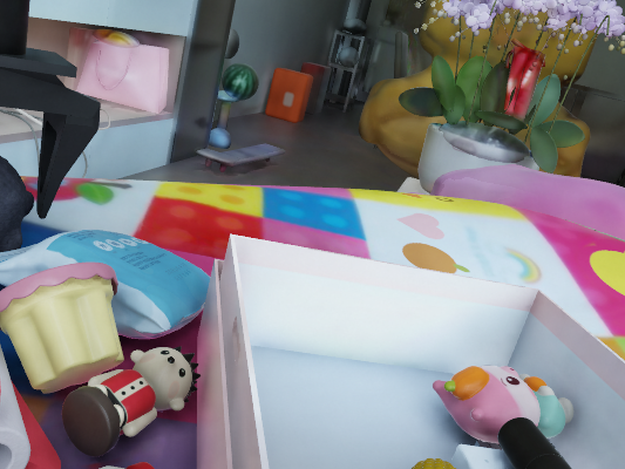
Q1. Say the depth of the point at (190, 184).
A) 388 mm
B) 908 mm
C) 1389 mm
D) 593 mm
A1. D) 593 mm

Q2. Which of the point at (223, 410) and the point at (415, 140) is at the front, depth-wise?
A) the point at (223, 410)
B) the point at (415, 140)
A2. A) the point at (223, 410)

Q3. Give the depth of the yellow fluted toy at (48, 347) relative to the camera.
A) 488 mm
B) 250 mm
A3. B) 250 mm

